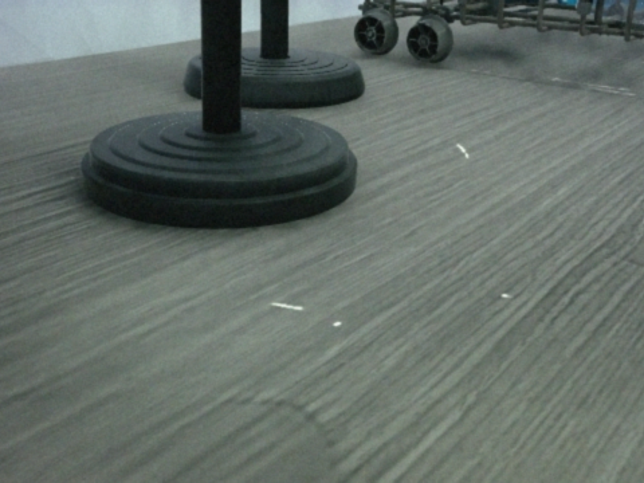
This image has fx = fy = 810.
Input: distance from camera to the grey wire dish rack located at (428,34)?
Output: 59.1 cm
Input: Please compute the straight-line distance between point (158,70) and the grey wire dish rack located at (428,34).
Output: 19.6 cm
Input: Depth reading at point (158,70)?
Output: 55.7 cm
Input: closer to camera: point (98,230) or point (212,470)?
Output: point (212,470)
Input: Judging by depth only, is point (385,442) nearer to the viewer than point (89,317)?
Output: yes
